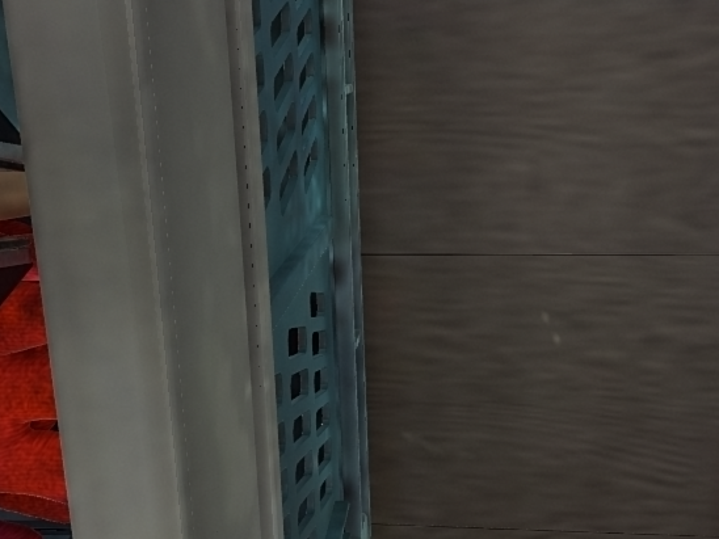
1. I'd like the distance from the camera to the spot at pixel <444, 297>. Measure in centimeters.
21.8 cm
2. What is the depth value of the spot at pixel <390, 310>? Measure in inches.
8.7 in
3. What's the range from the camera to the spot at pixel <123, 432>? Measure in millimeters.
66 mm
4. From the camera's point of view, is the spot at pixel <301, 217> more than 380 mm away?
no
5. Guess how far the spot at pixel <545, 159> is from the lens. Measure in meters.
0.206 m
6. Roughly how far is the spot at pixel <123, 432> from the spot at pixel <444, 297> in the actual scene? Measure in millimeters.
157 mm
